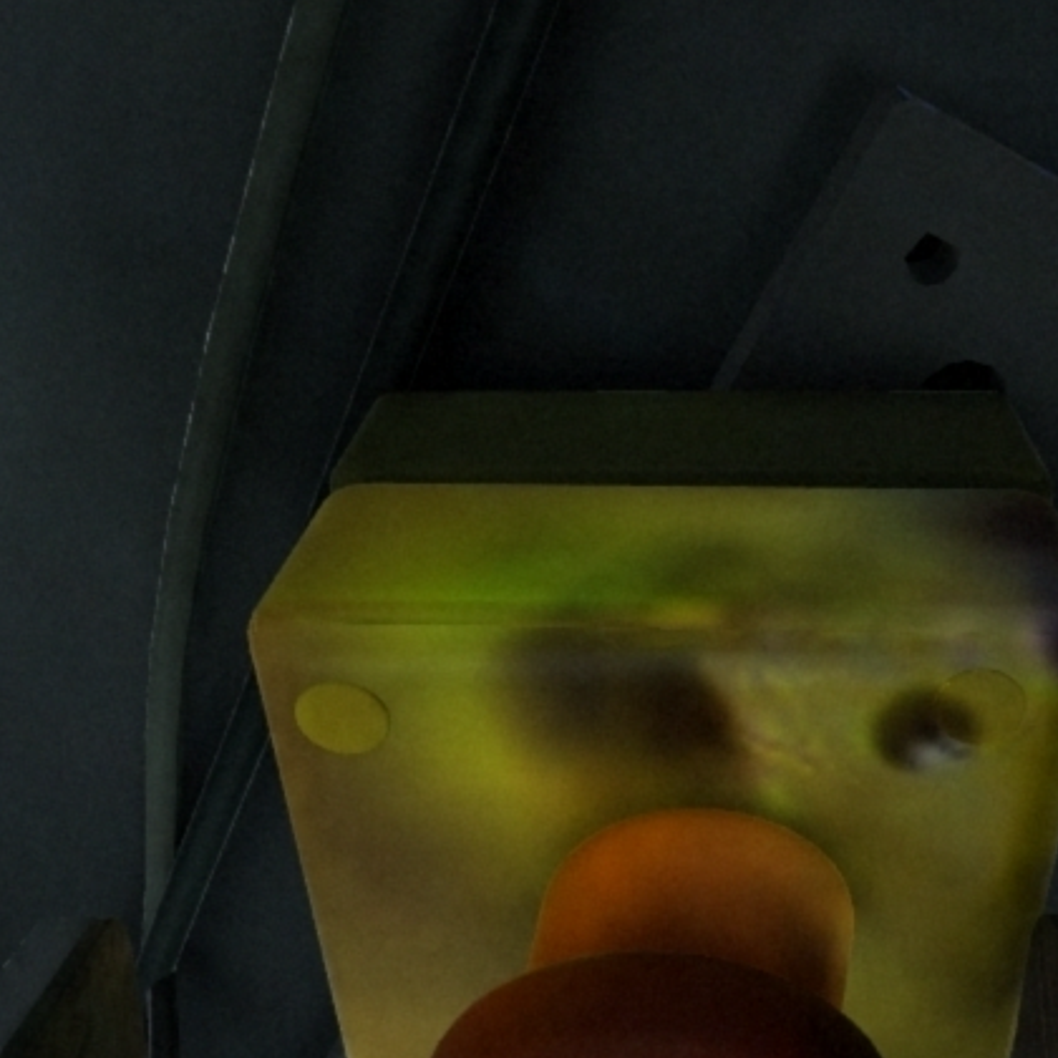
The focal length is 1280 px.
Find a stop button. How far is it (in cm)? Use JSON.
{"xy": [628, 830], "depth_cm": 11.4}
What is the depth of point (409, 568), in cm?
11.5
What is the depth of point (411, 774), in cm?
11.7
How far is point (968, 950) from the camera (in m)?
0.12
